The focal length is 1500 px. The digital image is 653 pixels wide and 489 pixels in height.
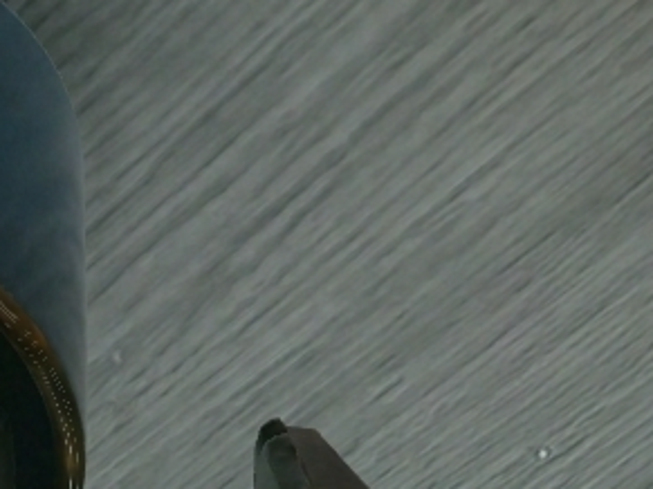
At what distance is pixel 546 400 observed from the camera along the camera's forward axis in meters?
0.255

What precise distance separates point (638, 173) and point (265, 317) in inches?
2.40

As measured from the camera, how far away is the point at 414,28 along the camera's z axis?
21.4cm

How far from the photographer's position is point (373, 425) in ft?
0.828

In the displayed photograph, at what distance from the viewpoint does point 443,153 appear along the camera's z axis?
8.90 inches

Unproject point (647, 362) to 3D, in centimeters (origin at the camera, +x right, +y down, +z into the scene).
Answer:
(5.3, 2.0, 25.3)

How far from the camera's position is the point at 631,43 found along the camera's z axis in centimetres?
22.1

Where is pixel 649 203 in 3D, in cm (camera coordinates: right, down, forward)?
(4.9, -0.6, 23.6)

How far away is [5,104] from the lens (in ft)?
0.523

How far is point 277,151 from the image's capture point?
0.222 metres

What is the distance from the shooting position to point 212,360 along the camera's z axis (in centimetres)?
24.0

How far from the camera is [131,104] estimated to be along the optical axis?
214 mm

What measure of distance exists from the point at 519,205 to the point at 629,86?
2.4 cm

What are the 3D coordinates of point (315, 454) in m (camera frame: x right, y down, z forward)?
(-0.001, 0.019, 0.137)

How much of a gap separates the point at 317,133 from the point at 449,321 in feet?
0.138
